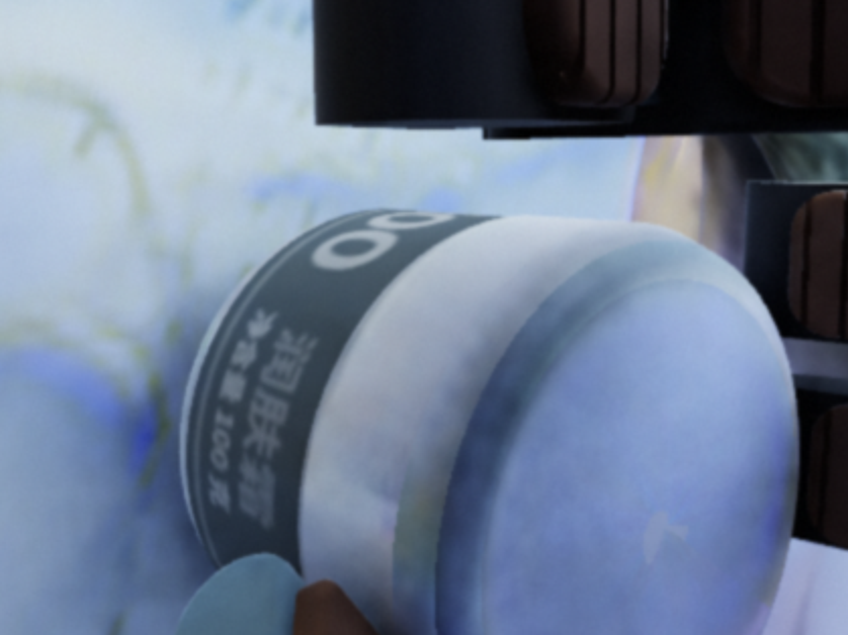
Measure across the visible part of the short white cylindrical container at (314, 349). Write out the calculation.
True size ≈ 5.0 cm
Endpoints: (206, 551), (390, 208)
Size in pixels = √((390 - 206)² + (551 - 208)²) = 389 px
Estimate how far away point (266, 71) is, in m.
0.15
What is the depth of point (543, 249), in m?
0.10
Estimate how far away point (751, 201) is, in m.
0.12
